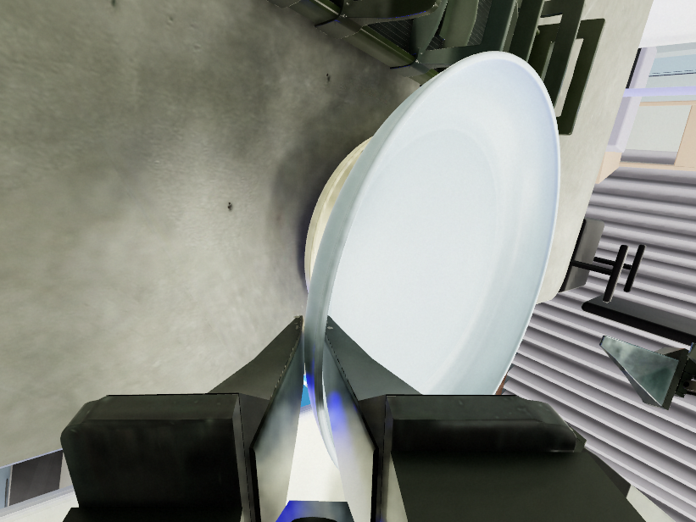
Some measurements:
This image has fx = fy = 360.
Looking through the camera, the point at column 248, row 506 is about 6.6 cm away.
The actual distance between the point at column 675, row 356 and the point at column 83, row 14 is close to 54.2 cm.
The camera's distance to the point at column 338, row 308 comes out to 14.7 cm.
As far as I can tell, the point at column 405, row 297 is 18.2 cm from the camera.
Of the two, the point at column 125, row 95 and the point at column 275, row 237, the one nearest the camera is the point at column 125, row 95.
